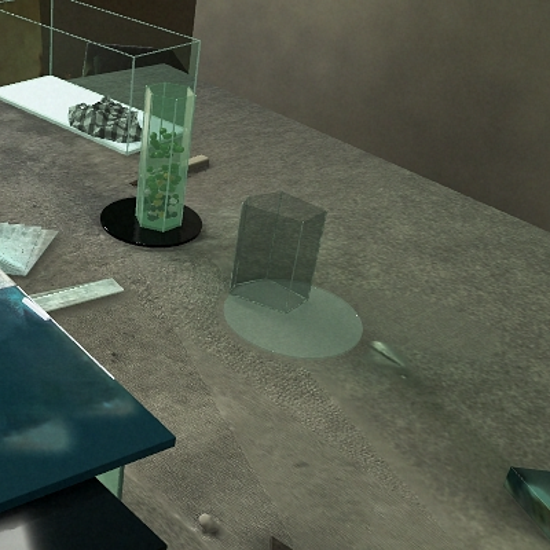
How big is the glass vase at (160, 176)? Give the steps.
Real span: about 23.8 cm
Edges: (155, 229), (171, 83)
Span in the image = sqrt((171 - 155)^2 + (229 - 83)^2) = 147 px
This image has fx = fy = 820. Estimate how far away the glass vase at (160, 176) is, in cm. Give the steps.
Distance from the camera = focal length * real span / span in the image = 820 * 23.8 / 147 = 132.8 cm
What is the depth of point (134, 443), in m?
0.654
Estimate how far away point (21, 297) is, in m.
0.820
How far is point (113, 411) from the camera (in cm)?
68.5
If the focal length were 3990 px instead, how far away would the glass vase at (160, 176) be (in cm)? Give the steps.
Distance from the camera = focal length * real span / span in the image = 3990 * 23.8 / 147 = 646.0 cm
